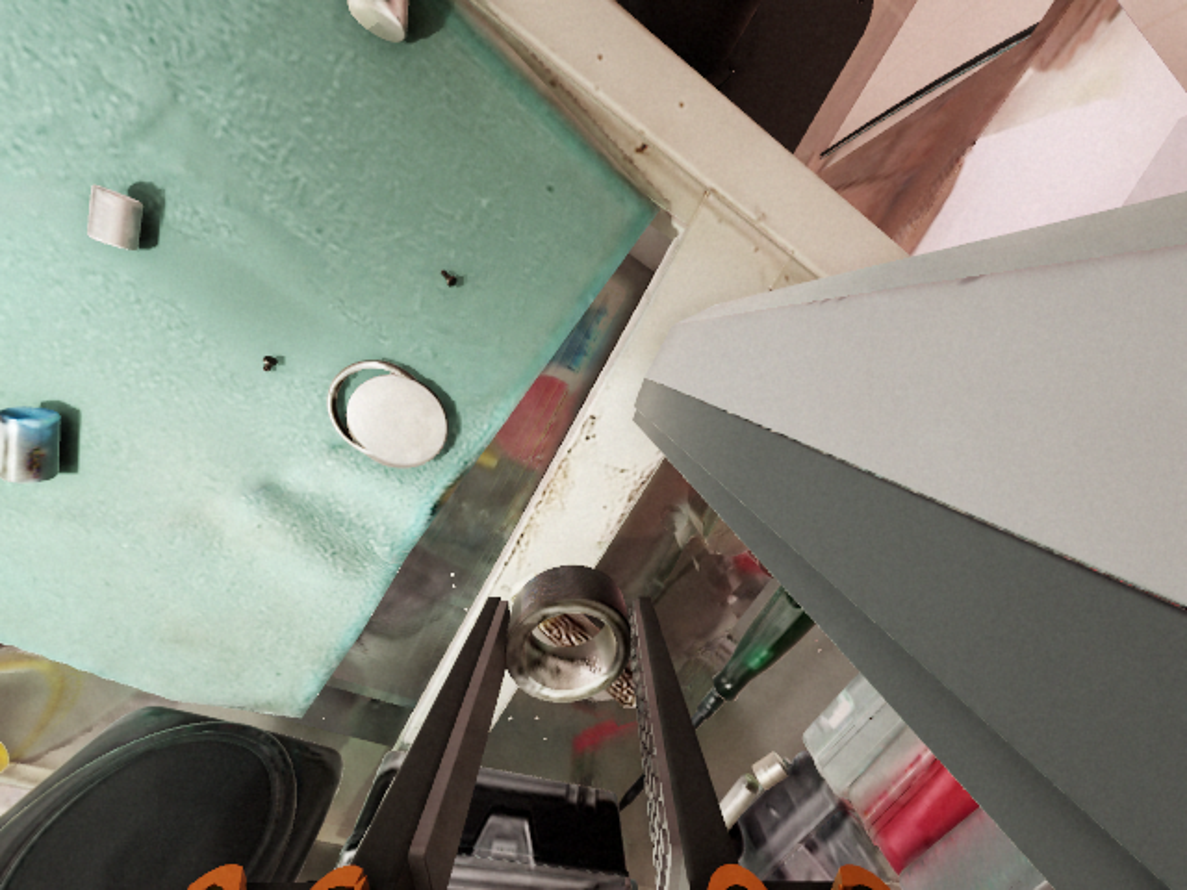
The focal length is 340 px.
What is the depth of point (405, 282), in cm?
12.9
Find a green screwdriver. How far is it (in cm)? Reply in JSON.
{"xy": [785, 625], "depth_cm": 17.4}
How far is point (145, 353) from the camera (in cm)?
12.8
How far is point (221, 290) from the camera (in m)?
0.125
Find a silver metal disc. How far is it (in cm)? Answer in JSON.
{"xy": [410, 408], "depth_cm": 13.9}
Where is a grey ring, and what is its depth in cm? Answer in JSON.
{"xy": [527, 655], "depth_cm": 12.0}
